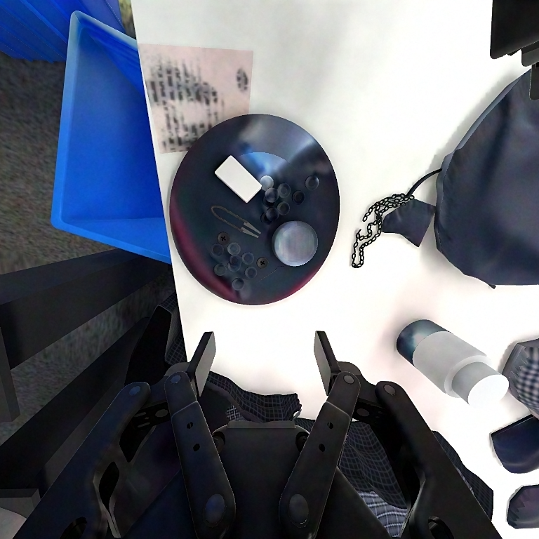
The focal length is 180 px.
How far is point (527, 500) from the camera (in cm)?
53.3
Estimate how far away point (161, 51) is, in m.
0.211
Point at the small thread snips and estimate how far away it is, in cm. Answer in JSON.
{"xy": [246, 223], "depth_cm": 26.4}
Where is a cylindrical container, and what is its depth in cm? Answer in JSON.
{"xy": [446, 368], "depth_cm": 26.9}
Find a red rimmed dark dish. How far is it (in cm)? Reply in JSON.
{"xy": [276, 137], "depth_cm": 24.0}
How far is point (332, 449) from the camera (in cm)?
6.8
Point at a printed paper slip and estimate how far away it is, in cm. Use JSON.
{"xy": [219, 90], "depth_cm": 22.6}
